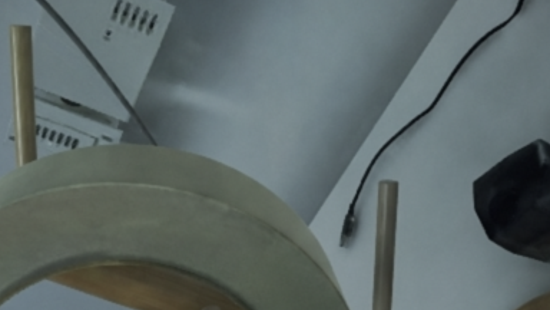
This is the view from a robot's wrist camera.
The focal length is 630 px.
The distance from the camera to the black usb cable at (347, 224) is 67.1 cm.
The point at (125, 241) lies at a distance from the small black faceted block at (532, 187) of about 31.1 cm.
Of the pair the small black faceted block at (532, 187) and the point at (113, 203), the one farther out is the small black faceted block at (532, 187).
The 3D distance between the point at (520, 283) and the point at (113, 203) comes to 37.3 cm.
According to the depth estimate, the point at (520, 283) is 43.6 cm from the camera.
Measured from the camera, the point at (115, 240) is 12.8 cm away.
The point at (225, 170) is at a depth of 14.7 cm.
